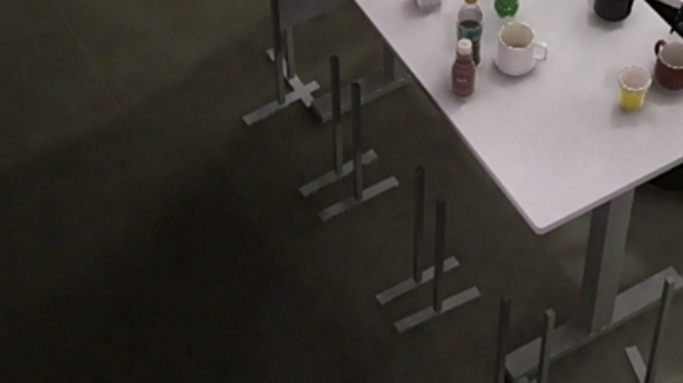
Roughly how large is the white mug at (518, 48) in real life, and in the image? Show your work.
Real span: about 11.0 cm
Opposite edges: (499, 68), (533, 34)
Span in pixels = sqrt((533 - 499)^2 + (68 - 34)^2) = 48 px
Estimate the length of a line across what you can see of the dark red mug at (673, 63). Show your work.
Real span: about 11.6 cm
Opposite edges: (672, 91), (675, 41)
Span in pixels = sqrt((675 - 672)^2 + (91 - 41)^2) = 50 px
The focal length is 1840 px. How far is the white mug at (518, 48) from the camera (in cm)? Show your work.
Distance from the camera = focal length * real span / span in pixels = 1840 * 11.0 / 48 = 421.7 cm
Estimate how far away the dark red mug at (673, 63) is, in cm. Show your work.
Distance from the camera = focal length * real span / span in pixels = 1840 * 11.6 / 50 = 426.9 cm
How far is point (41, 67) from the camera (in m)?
5.25
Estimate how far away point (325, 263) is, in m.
4.84
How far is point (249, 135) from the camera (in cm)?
511.0
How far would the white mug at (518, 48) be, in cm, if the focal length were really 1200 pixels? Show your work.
Distance from the camera = focal length * real span / span in pixels = 1200 * 11.0 / 48 = 275.0 cm
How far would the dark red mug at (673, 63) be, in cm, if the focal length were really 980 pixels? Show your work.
Distance from the camera = focal length * real span / span in pixels = 980 * 11.6 / 50 = 227.4 cm
